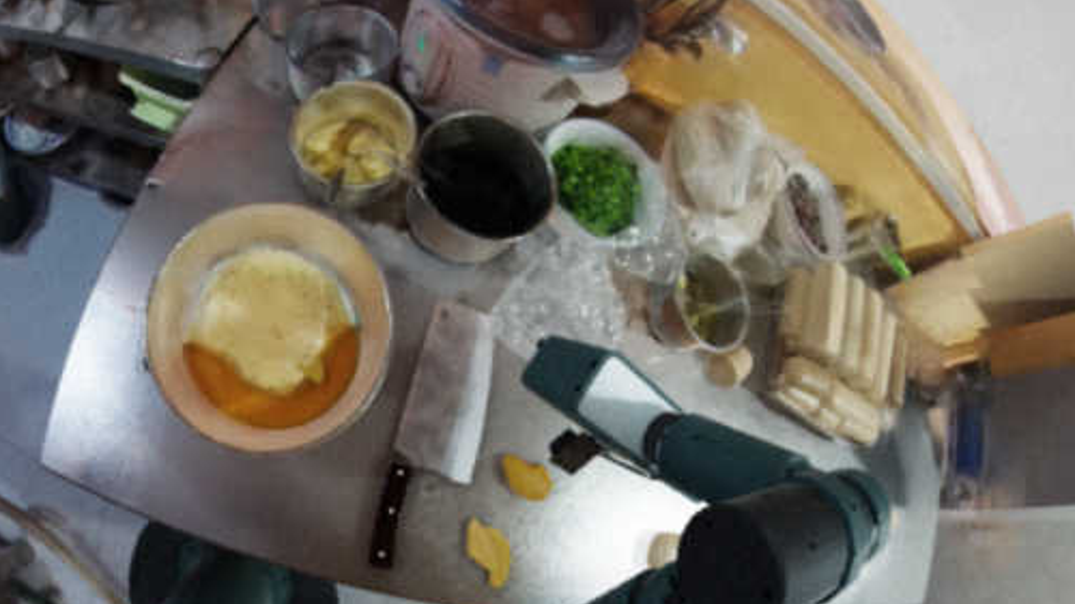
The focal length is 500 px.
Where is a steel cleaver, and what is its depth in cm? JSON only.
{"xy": [452, 392], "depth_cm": 52.4}
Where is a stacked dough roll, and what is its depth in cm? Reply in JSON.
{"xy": [843, 364], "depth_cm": 63.8}
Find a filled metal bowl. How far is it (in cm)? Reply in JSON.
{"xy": [244, 289], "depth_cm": 40.4}
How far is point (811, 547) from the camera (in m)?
0.141
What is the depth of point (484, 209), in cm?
55.2
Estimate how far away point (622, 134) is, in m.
0.598
